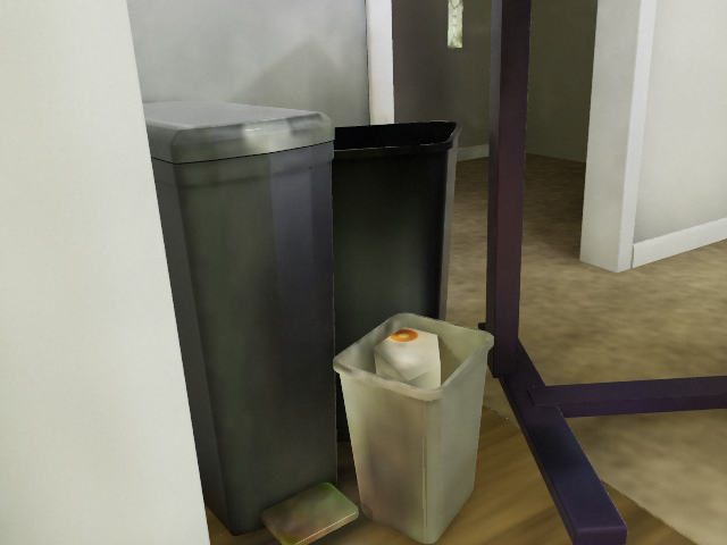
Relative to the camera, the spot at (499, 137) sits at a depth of 3.5ft.
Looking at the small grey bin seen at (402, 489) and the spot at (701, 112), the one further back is the spot at (701, 112).
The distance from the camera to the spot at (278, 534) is 3.1ft.
